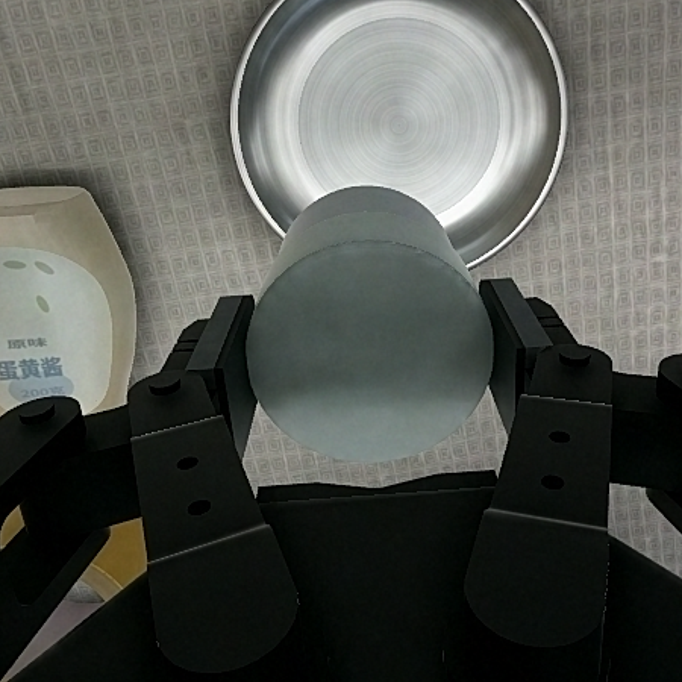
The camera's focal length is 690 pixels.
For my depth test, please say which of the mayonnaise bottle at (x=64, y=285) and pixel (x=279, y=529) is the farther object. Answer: mayonnaise bottle at (x=64, y=285)
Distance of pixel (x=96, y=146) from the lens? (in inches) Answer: 11.7
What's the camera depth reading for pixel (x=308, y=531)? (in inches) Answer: 3.2
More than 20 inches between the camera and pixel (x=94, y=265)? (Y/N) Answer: N
